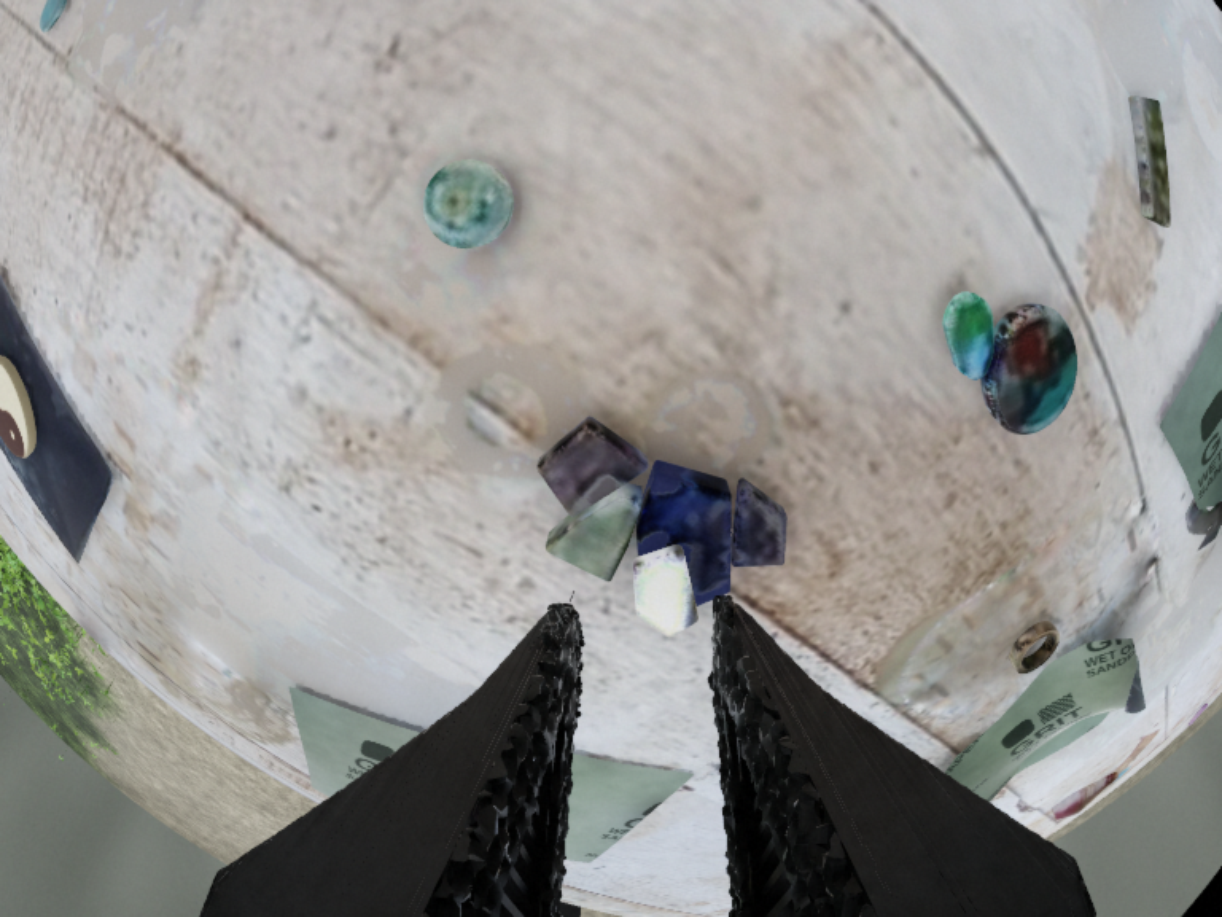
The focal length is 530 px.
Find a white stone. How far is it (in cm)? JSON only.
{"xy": [656, 596], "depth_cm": 10.6}
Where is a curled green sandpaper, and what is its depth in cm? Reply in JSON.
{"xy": [1087, 690], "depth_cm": 13.2}
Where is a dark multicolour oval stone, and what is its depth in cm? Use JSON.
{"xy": [1035, 363], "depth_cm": 8.6}
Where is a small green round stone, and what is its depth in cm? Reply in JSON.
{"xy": [474, 206], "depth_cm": 8.2}
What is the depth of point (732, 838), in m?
0.069
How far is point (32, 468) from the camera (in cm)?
11.6
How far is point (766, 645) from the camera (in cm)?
7.2
